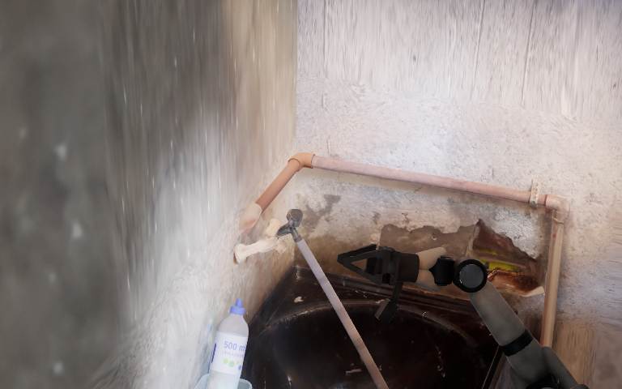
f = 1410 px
The z-distance from the camera to the pinkish wall pipe @ (401, 173) is 9.5 ft.
The depth of the white bottle @ (223, 365) is 8.5 ft.
The range from the camera to the spot at pixel (528, 312) is 9.7 ft.
In camera coordinates, the spot at pixel (373, 264) has a depth of 8.9 ft.
The camera is separated from the spot at pixel (320, 60) by 9.4 ft.
The pinkish wall pipe @ (401, 173) and the white bottle @ (223, 365) sit about 1.9 ft from each other.
The spot at pixel (490, 181) lies at roughly 9.4 ft from the camera.
Seen from the camera, the spot at pixel (340, 82) lies at a depth of 9.4 ft.
